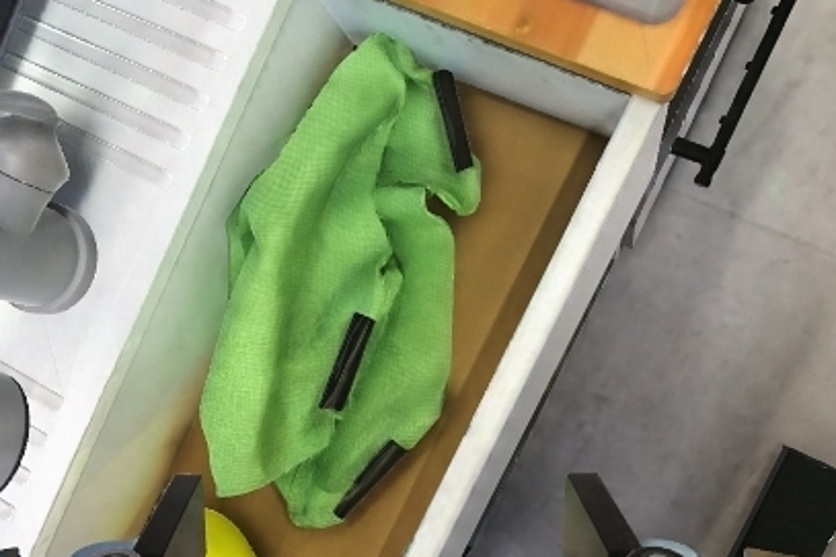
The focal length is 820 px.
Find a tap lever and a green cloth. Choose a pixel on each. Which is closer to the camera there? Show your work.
Tap lever: pixel (1, 140), depth ≈ 30.1 cm
Green cloth: pixel (339, 225), depth ≈ 40.5 cm
Compare the depths: 30.1 < 40.5
Closer: tap lever
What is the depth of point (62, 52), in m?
0.367
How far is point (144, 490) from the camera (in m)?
0.444
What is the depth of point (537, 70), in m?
0.333
